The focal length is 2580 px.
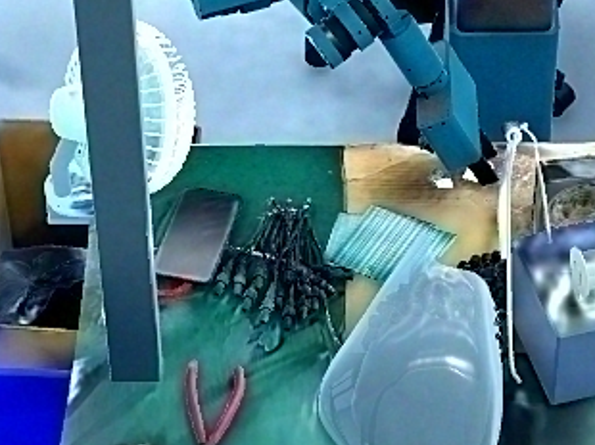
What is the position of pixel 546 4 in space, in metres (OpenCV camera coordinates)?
(0.318, -0.279, 3.317)

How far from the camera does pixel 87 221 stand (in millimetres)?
3244

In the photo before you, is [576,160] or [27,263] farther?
[27,263]

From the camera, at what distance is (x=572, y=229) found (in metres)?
3.02

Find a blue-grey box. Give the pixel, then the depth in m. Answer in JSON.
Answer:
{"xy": [578, 305], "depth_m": 2.932}

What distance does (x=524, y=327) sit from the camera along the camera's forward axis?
302.8cm

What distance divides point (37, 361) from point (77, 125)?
2.282 ft

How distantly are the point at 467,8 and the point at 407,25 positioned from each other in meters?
0.28

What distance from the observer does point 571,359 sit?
9.633 feet

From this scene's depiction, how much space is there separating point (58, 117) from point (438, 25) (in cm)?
145.8

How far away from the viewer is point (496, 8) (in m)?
3.32

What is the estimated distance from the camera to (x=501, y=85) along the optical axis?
3.41 metres

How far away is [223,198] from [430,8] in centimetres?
103.0

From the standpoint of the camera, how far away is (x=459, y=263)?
123.38 inches

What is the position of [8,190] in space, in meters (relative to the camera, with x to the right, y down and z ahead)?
(-0.454, -0.050, 4.049)

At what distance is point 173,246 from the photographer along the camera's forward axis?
3.16m
